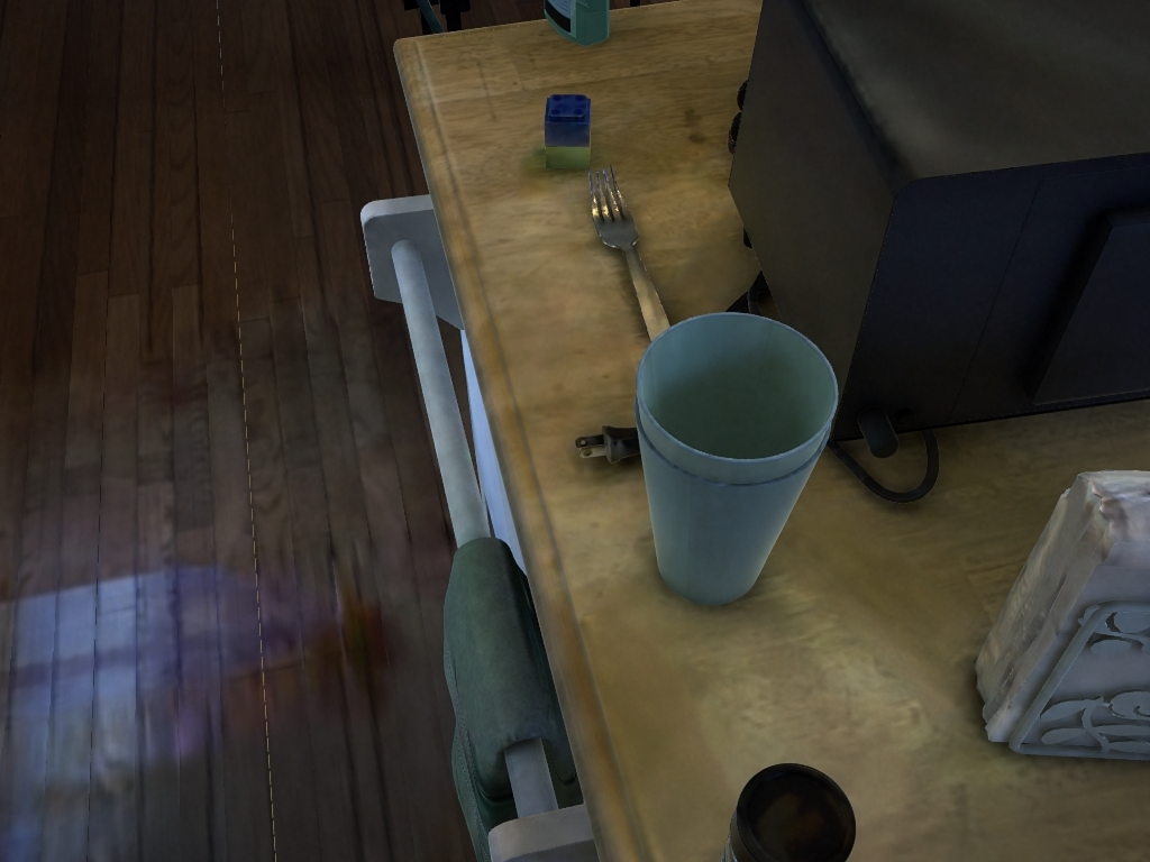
| sensor-to-blue cup seen at (710, 366) distance | 0.547 meters |
| the blue cup seen at (710, 366) grasp width | 0.088 meters |
| depth reading for the fork | 0.724 meters |
